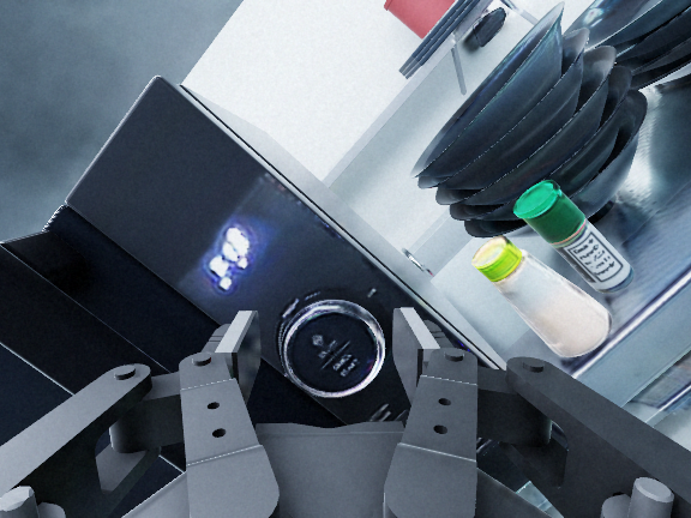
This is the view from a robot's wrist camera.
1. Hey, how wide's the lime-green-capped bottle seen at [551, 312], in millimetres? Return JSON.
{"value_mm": 37}
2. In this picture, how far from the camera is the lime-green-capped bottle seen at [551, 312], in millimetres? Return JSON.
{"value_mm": 244}
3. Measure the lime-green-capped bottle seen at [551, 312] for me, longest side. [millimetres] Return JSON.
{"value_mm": 71}
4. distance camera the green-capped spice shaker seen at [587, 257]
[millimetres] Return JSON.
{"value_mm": 257}
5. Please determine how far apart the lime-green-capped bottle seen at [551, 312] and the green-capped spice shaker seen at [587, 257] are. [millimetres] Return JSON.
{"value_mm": 47}
